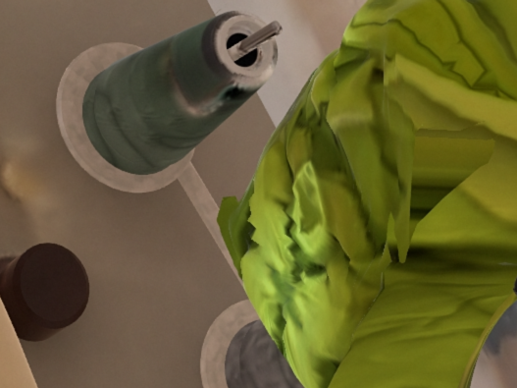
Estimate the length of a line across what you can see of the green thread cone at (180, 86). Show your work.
Real size ≈ 4.9 cm
Opposite edges: (157, 43), (207, 136)
Apparent size = √((207 - 157)² + (136 - 43)²) = 106 px
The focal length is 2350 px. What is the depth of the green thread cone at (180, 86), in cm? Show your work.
Distance from the camera = focal length · real size / apparent size = 2350 · 4.9 / 106 = 108.6 cm
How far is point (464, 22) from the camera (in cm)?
78.9
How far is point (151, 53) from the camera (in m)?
1.086
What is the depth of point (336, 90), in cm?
82.4
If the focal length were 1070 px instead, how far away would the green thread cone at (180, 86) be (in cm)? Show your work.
Distance from the camera = focal length · real size / apparent size = 1070 · 4.9 / 106 = 49.5 cm
